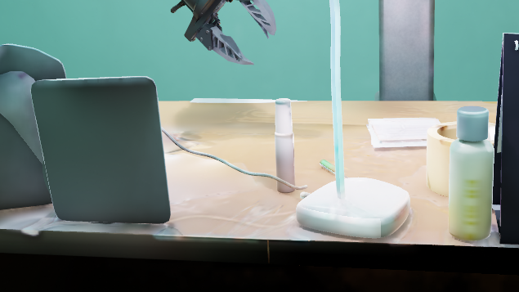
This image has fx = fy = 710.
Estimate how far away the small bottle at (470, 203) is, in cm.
68.2
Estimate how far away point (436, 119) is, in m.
1.075
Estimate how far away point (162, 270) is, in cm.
77.4
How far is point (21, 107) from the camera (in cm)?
73.3
